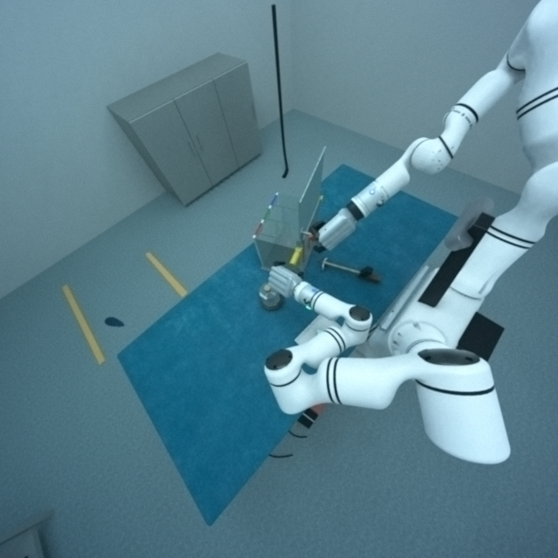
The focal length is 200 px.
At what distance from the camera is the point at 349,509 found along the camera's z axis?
1081 millimetres

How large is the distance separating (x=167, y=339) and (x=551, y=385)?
222.4 centimetres

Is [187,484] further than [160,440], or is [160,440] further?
[160,440]

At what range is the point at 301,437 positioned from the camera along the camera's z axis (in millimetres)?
1233

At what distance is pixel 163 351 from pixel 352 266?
0.898 meters

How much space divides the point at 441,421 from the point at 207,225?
222.3cm

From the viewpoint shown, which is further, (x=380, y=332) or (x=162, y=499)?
(x=162, y=499)

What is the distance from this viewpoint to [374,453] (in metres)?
1.174

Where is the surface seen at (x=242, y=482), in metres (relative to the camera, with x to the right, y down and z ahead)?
(-0.115, 0.636, 0.629)

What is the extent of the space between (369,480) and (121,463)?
1501mm

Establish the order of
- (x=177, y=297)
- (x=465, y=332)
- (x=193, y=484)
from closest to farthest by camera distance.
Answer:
(x=465, y=332)
(x=193, y=484)
(x=177, y=297)

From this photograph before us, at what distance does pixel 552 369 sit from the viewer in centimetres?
127.4

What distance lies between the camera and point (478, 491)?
3.499 feet

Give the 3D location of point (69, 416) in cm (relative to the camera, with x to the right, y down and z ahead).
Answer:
(-147.2, 96.9, 141.7)

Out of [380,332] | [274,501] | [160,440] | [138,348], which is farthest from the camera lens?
[160,440]

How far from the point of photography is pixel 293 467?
3.876 feet

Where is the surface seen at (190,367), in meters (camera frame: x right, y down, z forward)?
(-0.352, 0.352, 0.798)

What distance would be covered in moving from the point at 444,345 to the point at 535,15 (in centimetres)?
53.9

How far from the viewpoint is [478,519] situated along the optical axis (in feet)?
3.353

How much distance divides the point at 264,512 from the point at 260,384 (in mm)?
966

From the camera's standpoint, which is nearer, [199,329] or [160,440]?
[199,329]

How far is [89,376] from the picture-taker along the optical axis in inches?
60.12

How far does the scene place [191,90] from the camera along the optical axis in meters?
1.650
